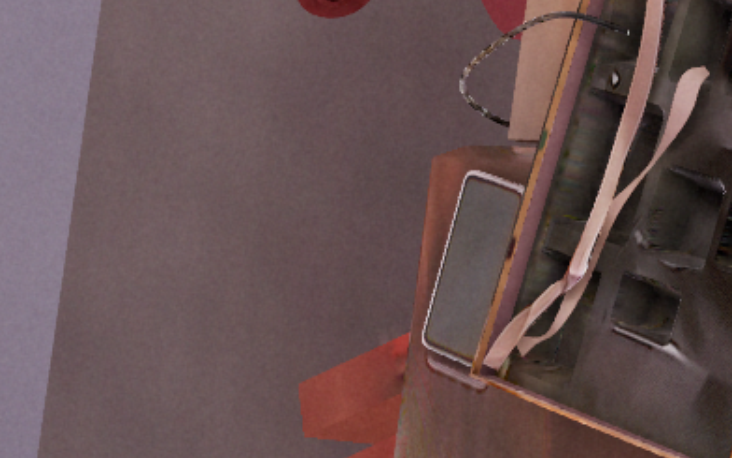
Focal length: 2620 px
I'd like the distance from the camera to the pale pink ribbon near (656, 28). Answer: 1.98 metres.
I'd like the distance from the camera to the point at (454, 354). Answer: 2.18 metres.
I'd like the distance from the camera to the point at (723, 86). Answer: 1.95 metres.
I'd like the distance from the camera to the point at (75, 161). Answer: 3.76 metres.
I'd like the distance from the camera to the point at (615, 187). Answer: 2.01 metres.
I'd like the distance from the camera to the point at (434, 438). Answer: 2.20 metres.
